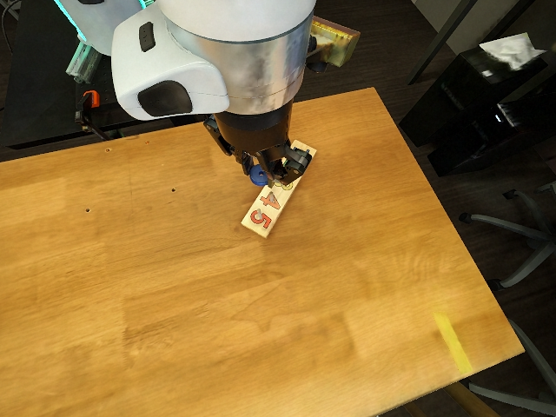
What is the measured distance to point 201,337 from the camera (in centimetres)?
31.1

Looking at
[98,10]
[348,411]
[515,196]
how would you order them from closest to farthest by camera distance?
[348,411] < [98,10] < [515,196]

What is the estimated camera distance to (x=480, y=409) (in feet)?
1.287

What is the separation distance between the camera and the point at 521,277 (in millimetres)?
1010

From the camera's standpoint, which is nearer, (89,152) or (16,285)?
(16,285)

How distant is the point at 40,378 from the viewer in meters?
0.287

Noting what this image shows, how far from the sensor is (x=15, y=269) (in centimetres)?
33.1

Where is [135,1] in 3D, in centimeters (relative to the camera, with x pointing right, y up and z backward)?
(-28.8, 41.8, -39.1)

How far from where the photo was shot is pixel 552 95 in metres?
0.966

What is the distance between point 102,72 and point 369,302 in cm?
75.8

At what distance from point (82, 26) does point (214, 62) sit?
1.818ft

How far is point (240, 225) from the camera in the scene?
1.215 ft

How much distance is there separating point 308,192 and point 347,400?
0.343 metres

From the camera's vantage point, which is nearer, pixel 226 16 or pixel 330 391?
pixel 226 16

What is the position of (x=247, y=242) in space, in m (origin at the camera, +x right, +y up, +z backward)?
(-0.057, -0.064, -0.361)

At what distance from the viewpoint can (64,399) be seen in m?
0.281

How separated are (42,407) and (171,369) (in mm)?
180

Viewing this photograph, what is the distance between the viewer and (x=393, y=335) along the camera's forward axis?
1.059 ft

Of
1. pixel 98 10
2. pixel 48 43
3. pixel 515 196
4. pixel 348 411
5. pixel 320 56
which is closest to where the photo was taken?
pixel 320 56

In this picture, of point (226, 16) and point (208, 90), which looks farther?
point (208, 90)

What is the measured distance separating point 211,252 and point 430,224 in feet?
1.407

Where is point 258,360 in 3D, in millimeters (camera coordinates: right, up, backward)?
(-31, -240, -305)

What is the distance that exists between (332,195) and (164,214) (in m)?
0.332
